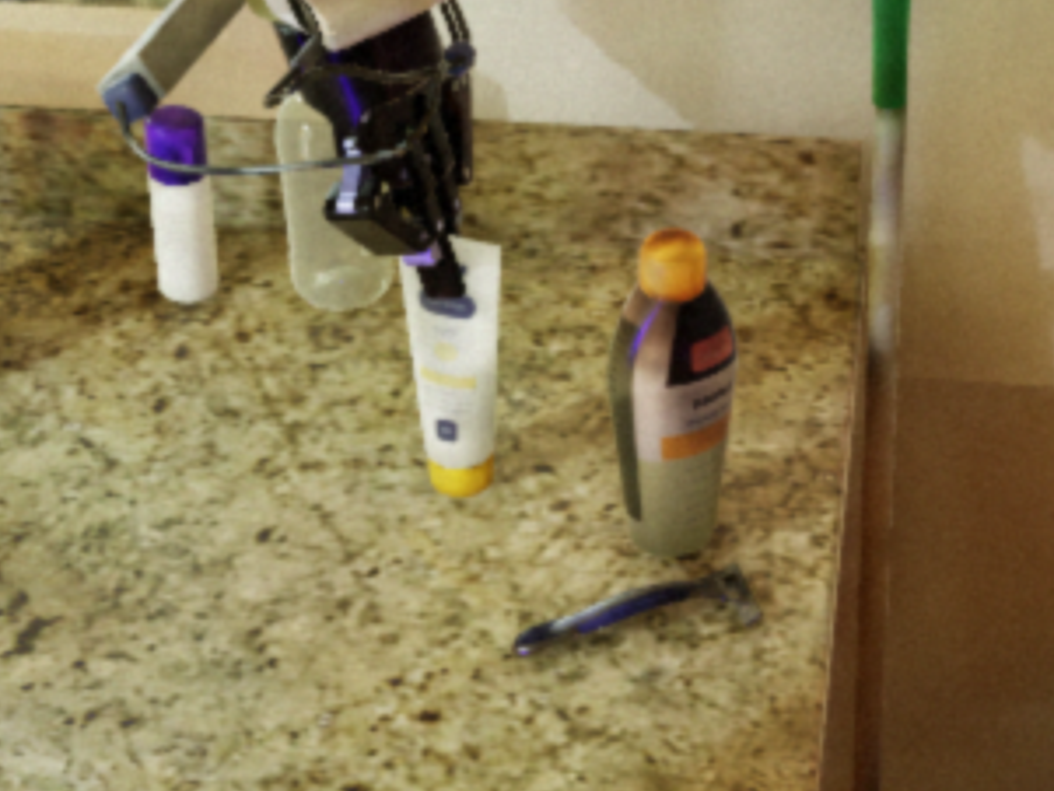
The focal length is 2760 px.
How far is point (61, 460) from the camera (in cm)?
152.3
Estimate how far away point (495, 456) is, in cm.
151.5
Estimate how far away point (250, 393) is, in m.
1.56
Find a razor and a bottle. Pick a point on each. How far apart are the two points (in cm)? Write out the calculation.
Razor: at (723, 586), depth ~ 140.7 cm
Bottle: at (677, 509), depth ~ 142.4 cm
Difference across the image ~ 4.5 cm
Depth difference = 142.4 - 140.7 = 1.7 cm
Straight-line distance = sqrt(difference across the image**2 + depth difference**2) = sqrt(4.5**2 + 1.7**2) = 4.8 cm
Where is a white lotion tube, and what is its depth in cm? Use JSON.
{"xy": [442, 386], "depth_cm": 144.5}
